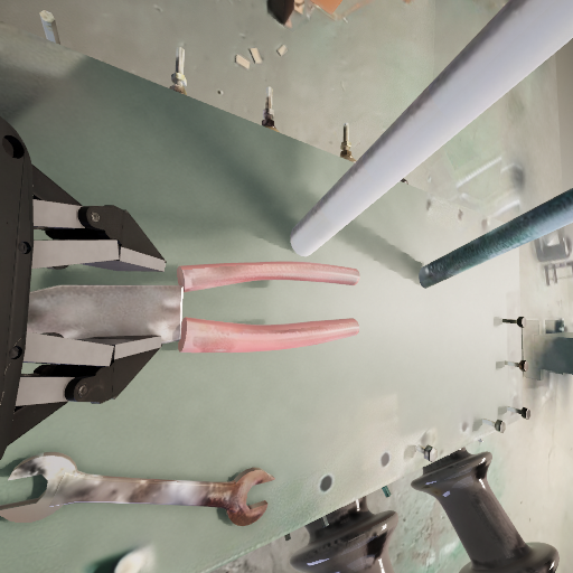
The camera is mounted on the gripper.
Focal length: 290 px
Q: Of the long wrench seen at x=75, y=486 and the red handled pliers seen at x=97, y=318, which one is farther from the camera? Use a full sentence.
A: For the red handled pliers seen at x=97, y=318 versus the long wrench seen at x=75, y=486, the deeper object is the long wrench.
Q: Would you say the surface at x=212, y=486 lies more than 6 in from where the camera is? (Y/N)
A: Y
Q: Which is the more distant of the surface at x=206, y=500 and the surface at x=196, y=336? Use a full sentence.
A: Of the surface at x=206, y=500 and the surface at x=196, y=336, the one sitting further away is the surface at x=206, y=500.
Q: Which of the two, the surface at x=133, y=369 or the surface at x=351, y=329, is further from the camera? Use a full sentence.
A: Measured from the camera, the farther of the surface at x=133, y=369 and the surface at x=351, y=329 is the surface at x=351, y=329.
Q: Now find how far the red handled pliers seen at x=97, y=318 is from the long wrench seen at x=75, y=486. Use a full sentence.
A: The Euclidean distance from the long wrench seen at x=75, y=486 to the red handled pliers seen at x=97, y=318 measures 4.6 in.
